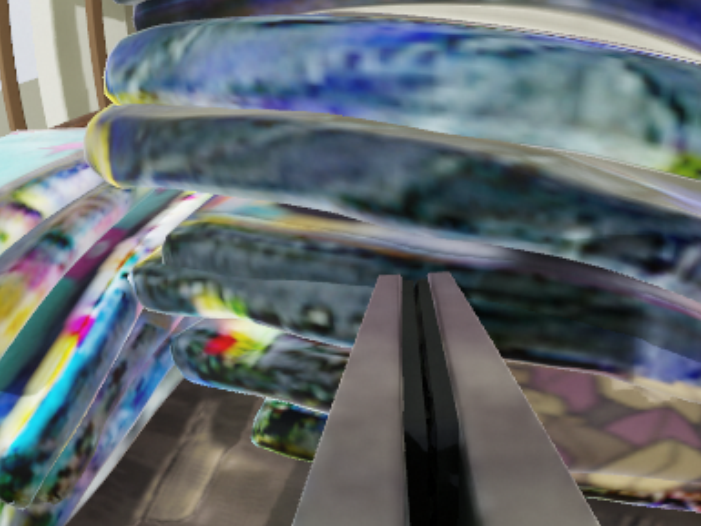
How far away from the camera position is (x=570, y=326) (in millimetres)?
68

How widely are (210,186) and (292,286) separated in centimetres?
2.9

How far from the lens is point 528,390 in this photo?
0.09m

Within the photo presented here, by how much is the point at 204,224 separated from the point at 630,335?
3.92 inches

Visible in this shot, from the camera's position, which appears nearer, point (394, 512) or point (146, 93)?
point (394, 512)

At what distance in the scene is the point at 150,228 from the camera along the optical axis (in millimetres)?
138

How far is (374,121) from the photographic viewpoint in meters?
0.07

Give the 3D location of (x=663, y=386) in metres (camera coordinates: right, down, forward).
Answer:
(0.062, 0.024, 0.065)

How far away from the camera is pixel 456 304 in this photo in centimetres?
5.8

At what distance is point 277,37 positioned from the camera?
0.07 meters

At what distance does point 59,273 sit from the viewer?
10.0cm

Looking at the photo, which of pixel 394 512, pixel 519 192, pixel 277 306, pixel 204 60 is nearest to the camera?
pixel 394 512

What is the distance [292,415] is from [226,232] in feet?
0.19

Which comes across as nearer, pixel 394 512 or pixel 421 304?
pixel 394 512

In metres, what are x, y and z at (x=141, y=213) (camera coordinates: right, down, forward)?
(-0.082, -0.020, 0.152)

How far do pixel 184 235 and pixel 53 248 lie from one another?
3.9 cm

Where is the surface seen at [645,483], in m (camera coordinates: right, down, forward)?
(0.072, 0.055, 0.076)

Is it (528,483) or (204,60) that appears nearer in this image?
(528,483)

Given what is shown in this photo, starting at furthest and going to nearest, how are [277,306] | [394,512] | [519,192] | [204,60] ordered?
[277,306] → [204,60] → [519,192] → [394,512]

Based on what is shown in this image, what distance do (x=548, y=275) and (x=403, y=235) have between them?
1.27 inches

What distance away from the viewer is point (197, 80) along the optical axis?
0.08m

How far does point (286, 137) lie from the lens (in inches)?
2.63

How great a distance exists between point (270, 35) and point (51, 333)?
9.9 cm
